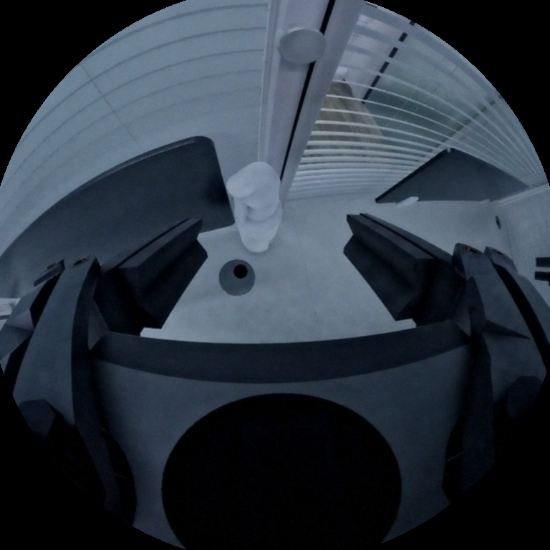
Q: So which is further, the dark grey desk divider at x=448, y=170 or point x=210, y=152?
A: In this photo, of the dark grey desk divider at x=448, y=170 and point x=210, y=152, the more distant one is the dark grey desk divider at x=448, y=170.
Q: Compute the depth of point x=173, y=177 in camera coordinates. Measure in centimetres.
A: Point x=173, y=177 appears at a camera distance of 17cm.
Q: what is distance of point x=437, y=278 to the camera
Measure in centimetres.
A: The distance from the camera to point x=437, y=278 is 4cm.
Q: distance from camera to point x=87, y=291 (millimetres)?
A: The range from the camera to point x=87, y=291 is 24mm.
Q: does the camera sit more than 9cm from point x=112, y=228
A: Yes
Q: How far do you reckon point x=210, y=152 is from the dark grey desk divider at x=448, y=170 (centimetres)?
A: The real-world distance between point x=210, y=152 and the dark grey desk divider at x=448, y=170 is approximately 38cm.
